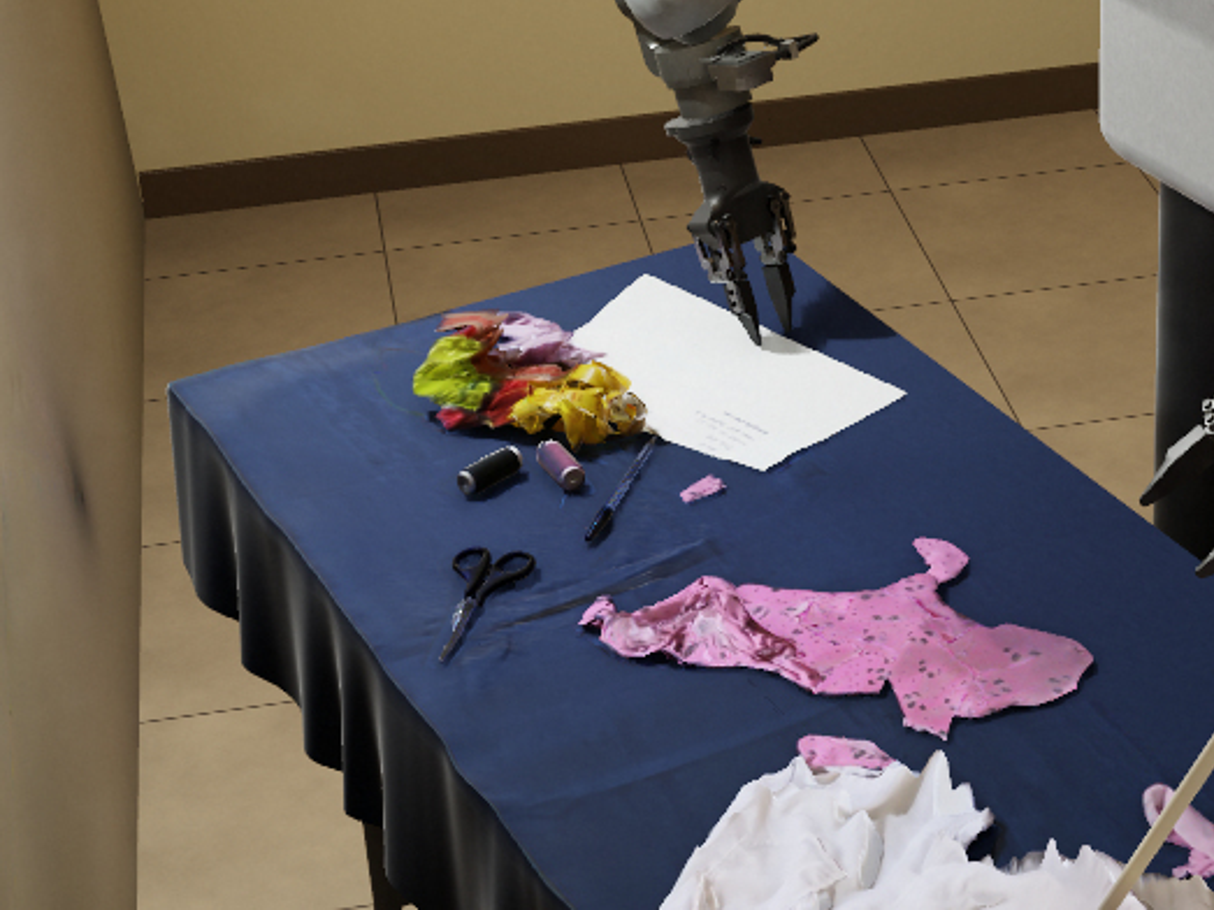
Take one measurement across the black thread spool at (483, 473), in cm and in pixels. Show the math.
True size ≈ 5.8 cm
Edge pixels: (457, 487), (521, 455)
Size in the image = sqrt((521 - 457)^2 + (487 - 455)^2) = 72 px
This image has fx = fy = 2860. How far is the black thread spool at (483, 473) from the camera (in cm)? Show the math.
Distance = focal length * true size / size in the image = 2860 * 5.8 / 72 = 230.4 cm
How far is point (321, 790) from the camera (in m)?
3.182
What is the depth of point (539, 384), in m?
2.325
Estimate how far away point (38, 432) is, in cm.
288.2
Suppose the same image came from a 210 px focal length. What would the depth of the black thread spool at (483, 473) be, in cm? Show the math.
Distance = focal length * true size / size in the image = 210 * 5.8 / 72 = 16.9 cm
